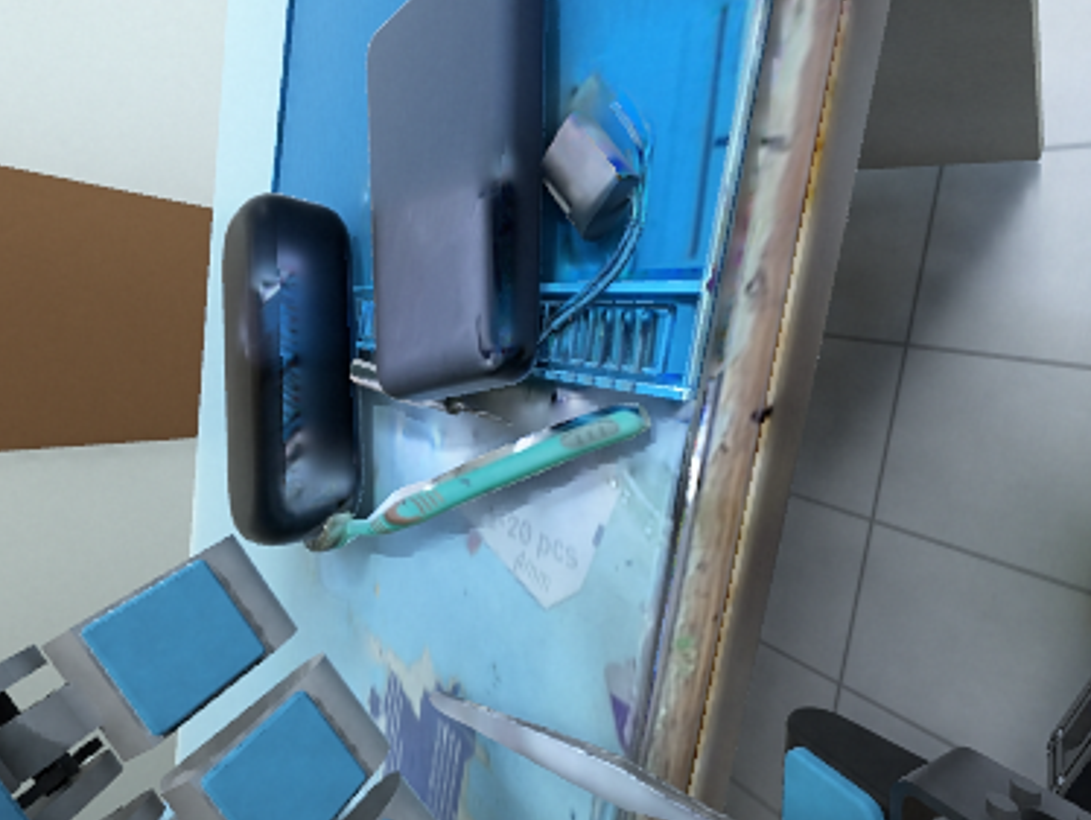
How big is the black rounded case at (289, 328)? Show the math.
Real size ~ 13.9 cm
Edges: (284, 196), (298, 542)
Apparent size = sqrt((298 - 284)**2 + (542 - 196)**2) = 346 px
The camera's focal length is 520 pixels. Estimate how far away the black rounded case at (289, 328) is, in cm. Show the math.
Depth = focal length * real size / apparent size = 520 * 13.9 / 346 = 20.9 cm
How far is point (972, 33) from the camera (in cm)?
48.4
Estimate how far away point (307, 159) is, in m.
0.277
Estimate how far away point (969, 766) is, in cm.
8.7
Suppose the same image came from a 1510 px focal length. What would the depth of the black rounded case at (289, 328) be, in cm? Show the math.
Depth = focal length * real size / apparent size = 1510 * 13.9 / 346 = 60.7 cm
